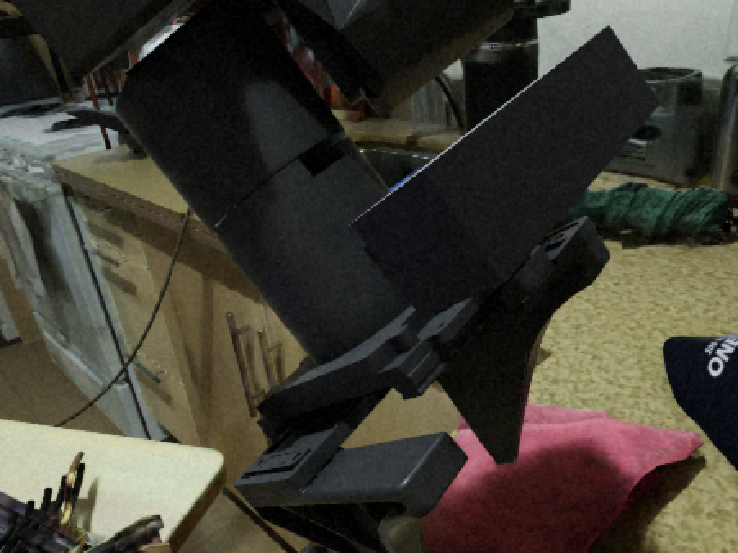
The vector from the green folded umbrella at pixel (635,210) to point (465,457) has a length of 58 cm.
The estimated distance from point (189,365) to point (563,442) is 109 cm.
From the lens, point (563,442) is about 36 cm away.
The distance from point (223,59) to point (316,434) is 12 cm.
Relative to the camera, point (465,457) sits at a depth of 15 cm.
The camera's distance to the green folded umbrella at pixel (635,210) comes out to 66 cm.
